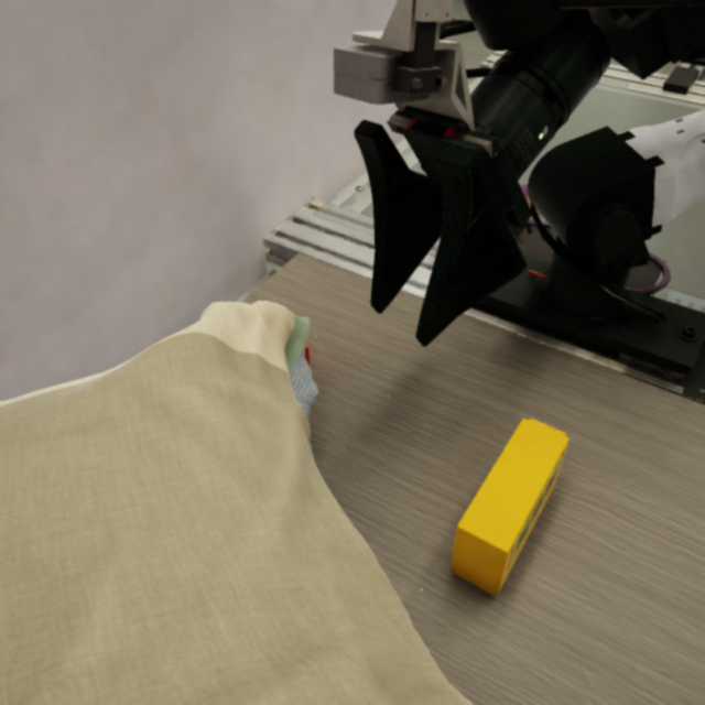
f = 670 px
### Which is nearer to us in this shot, the spot at pixel (231,106) or the yellow-orange block at (502,522)? Use a full sentence.
Between the spot at pixel (231,106) and the yellow-orange block at (502,522), the one that comes first in depth is the yellow-orange block at (502,522).

### Find the distance between the spot at pixel (419,653) and the camera. Round it. Use a full sentence.
In this image, the depth of the spot at pixel (419,653) is roughly 25 centimeters.

### Does the spot at pixel (427,195) lie farther from the camera than the spot at pixel (283,530)? True or false?
true

### Camera distance of the spot at pixel (562,660)? Round it. Use a full sentence.
In this image, the depth of the spot at pixel (562,660) is roughly 38 centimeters.

### Say the depth of the spot at pixel (114,193). Round it. Use a full sentence.
From the lens, the spot at pixel (114,193) is about 51 centimeters away.

### Checking: how far is the spot at pixel (453,466) from my camera right now? Round it. Use a full sentence.
From the viewpoint of this photo, the spot at pixel (453,466) is 48 centimeters away.

### Judging from the image, how far is the yellow-orange block at (502,522) from the spot at pixel (419,653)? Round it. Use a full sentence.
A straight line from the yellow-orange block at (502,522) to the spot at pixel (419,653) would be 15 centimeters long.

